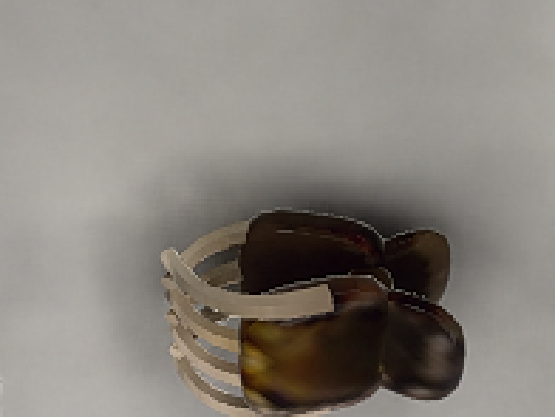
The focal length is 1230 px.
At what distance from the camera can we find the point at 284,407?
0.116 metres

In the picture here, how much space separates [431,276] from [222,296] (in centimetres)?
2.3

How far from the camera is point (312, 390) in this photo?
115 mm

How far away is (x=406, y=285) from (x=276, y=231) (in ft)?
0.046

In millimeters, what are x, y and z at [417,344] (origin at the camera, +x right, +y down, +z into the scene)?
(13, 12, 111)

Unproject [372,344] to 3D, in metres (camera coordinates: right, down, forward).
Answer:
(0.009, 0.012, 0.112)

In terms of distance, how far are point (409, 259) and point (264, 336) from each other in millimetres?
17

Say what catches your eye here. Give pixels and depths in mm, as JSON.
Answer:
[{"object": "brown hair clip", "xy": [295, 287], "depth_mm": 108}]

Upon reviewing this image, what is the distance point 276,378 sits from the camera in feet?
0.369

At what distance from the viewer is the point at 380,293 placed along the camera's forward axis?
11.0cm

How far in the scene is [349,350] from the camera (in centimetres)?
11.2

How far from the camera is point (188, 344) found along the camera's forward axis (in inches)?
4.61

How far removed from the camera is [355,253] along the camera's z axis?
114mm

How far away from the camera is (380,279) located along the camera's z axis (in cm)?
11.4
